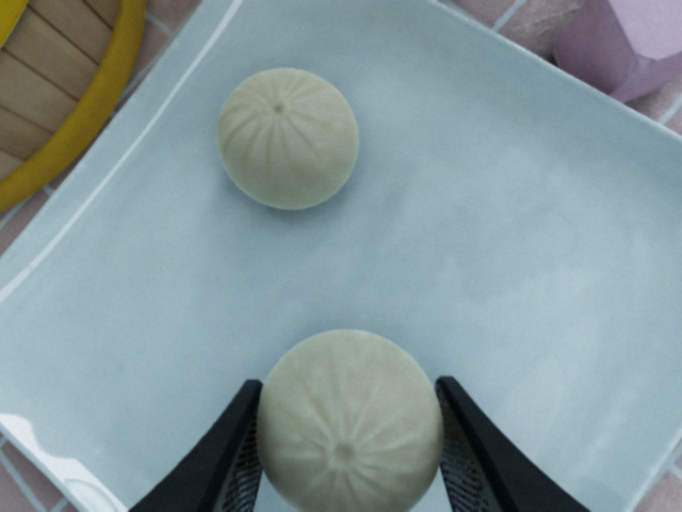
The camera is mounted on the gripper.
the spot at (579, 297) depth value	6 in
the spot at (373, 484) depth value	3 in
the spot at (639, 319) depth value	5 in
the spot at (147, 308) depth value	6 in
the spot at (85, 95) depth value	7 in
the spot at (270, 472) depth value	4 in
